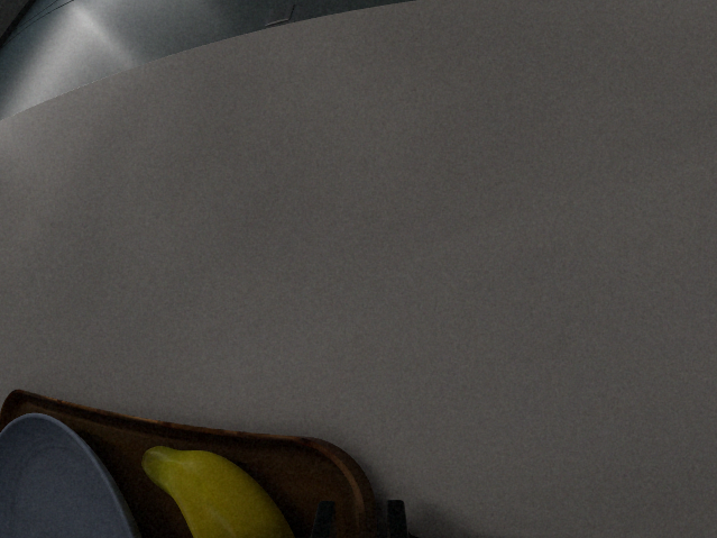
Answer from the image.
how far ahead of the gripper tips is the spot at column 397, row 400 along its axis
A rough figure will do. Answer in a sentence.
Looking down the gripper's axis, the fingertips are behind the spot at column 397, row 400 by 3 centimetres.

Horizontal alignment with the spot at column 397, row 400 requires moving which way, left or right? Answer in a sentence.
Horizontally, the spot at column 397, row 400 is offset from the gripper to the right.

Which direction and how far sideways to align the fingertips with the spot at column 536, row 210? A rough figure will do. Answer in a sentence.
The sideways correction needed to align the end effector with the spot at column 536, row 210 is 8 centimetres right.

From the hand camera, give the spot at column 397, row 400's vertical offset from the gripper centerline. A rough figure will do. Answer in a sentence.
In the gripper's frame, the spot at column 397, row 400 sits relative to its pointing line, up or down, at 4 centimetres up.

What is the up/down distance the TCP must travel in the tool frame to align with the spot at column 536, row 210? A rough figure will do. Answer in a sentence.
In the wrist camera image, the vertical offset of the spot at column 536, row 210 from the gripper's pointing line is 13 centimetres up.

